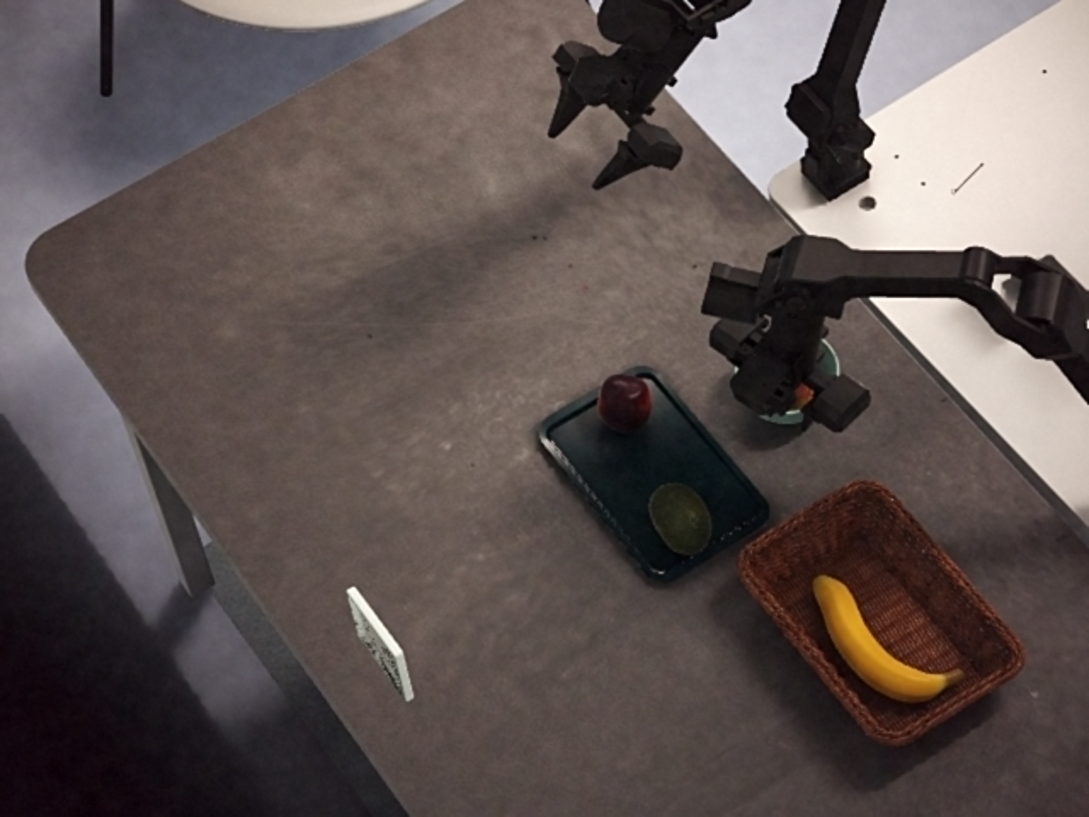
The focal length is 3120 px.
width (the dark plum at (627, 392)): 0.06 m
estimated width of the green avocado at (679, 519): 0.06 m
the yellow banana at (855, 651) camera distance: 3.38 m
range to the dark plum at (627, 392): 3.57 m
